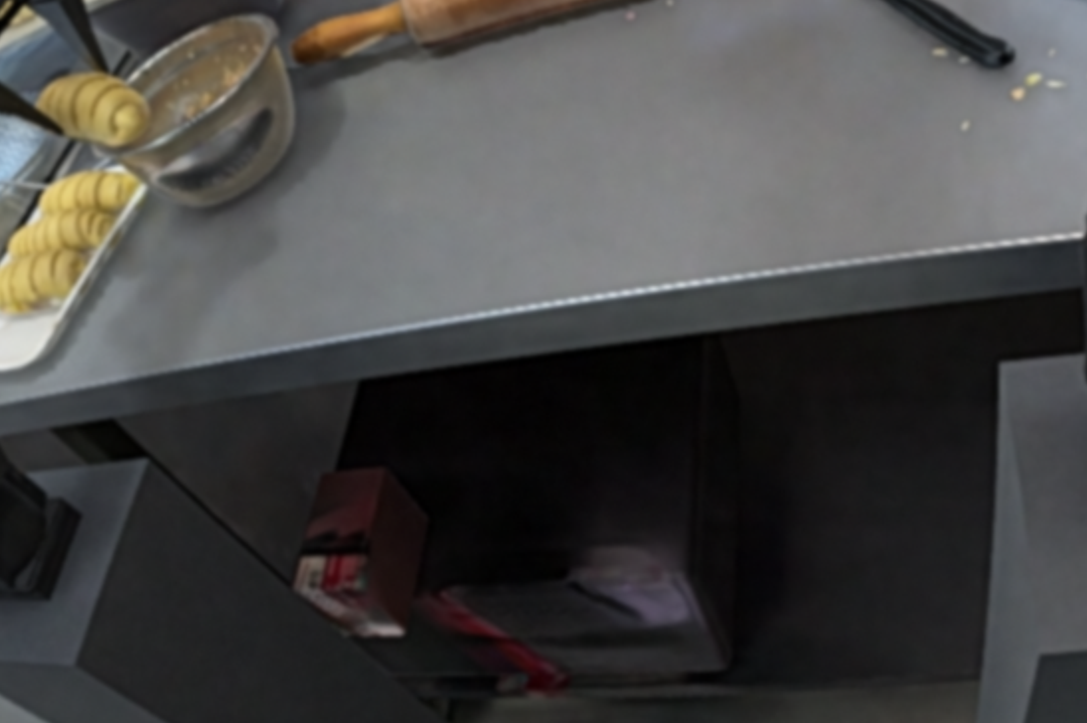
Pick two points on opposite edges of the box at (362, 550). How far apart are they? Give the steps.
True span ≈ 12.4 cm
Opposite edges: (302, 538), (419, 562)
Span in the image = √((419 − 302)² + (562 − 538)²) = 119 px
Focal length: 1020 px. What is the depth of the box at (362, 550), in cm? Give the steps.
Depth = focal length × true span ÷ span in the image = 1020 × 12.4 ÷ 119 = 106.3 cm
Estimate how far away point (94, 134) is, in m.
0.590
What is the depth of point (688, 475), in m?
0.978
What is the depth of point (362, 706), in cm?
81.0
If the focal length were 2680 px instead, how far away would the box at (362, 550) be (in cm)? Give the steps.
Depth = focal length × true span ÷ span in the image = 2680 × 12.4 ÷ 119 = 279.3 cm
